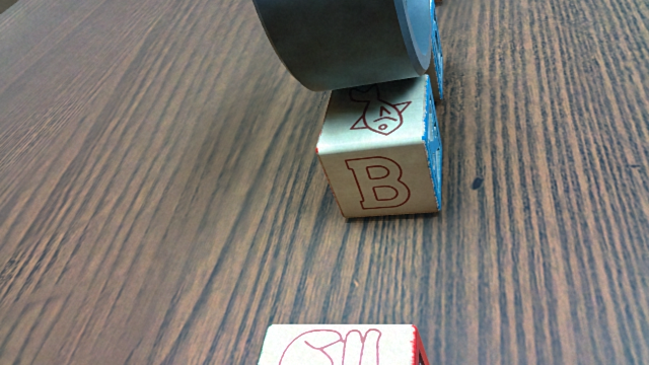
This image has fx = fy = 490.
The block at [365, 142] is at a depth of 13 cm.
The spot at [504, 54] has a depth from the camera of 19 cm.
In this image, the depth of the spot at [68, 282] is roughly 17 cm.
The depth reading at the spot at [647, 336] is 10 cm.
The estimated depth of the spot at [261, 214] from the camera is 17 cm.
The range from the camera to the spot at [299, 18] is 11 cm.
